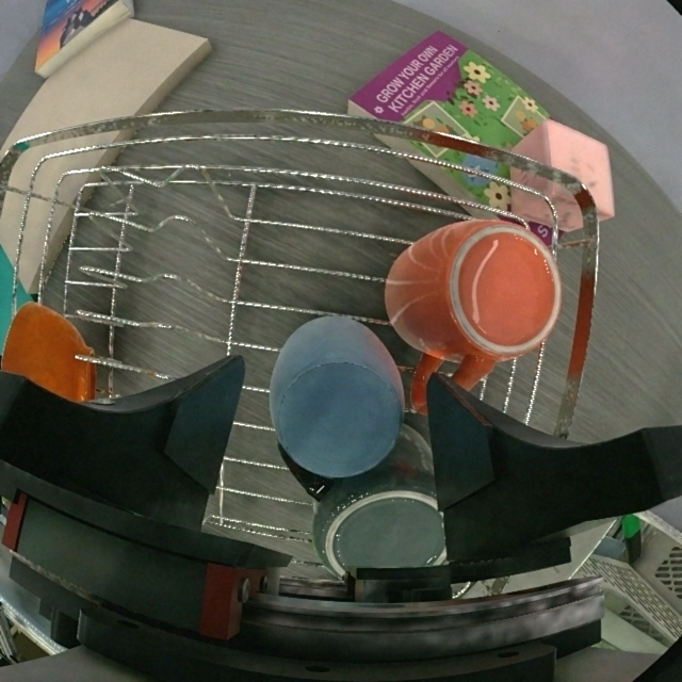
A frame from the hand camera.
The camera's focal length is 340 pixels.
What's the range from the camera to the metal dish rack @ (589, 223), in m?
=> Roughly 0.153m from the viewpoint.
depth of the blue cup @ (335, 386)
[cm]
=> 13.3cm from the camera.
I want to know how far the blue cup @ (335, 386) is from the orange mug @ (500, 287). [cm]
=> It comes to 8.1cm.
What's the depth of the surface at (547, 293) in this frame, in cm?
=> It's about 13.5cm away.
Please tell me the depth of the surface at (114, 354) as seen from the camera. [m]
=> Roughly 0.269m.
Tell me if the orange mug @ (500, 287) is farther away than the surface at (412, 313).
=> nope
